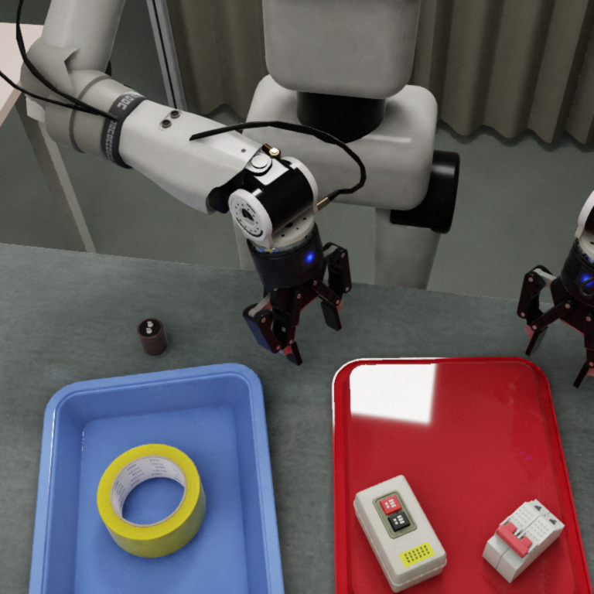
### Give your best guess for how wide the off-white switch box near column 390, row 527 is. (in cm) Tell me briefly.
6.4cm wide.

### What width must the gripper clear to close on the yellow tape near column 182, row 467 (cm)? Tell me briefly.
Probably around 10.8cm.

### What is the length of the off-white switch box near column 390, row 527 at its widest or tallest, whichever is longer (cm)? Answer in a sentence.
It's 10.3cm long.

